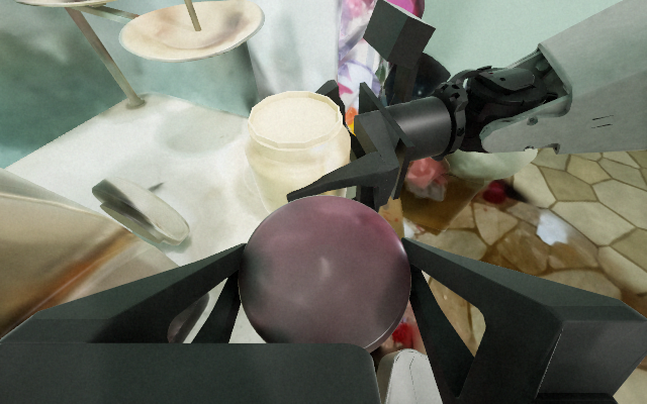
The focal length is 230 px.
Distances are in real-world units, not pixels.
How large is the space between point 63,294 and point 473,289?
0.179m

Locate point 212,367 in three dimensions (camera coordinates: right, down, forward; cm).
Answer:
(-1.8, 2.8, 3.9)

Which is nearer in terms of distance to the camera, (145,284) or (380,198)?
(145,284)

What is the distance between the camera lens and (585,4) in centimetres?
117.8

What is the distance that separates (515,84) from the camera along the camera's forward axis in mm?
201

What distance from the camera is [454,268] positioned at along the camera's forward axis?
0.242 ft

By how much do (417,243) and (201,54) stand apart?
22.0cm

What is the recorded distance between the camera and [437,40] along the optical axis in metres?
1.522

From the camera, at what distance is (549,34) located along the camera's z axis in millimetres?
1304

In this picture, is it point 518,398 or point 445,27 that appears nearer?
point 518,398

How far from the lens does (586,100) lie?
0.171 meters

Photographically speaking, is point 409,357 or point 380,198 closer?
point 380,198

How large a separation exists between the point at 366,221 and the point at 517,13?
6.234 feet

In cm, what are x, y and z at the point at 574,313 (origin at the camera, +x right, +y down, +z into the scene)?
(4.7, 2.1, 4.4)

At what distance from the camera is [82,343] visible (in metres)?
0.041

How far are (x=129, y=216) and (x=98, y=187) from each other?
0.029m

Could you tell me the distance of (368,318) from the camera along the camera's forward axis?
9.3 centimetres
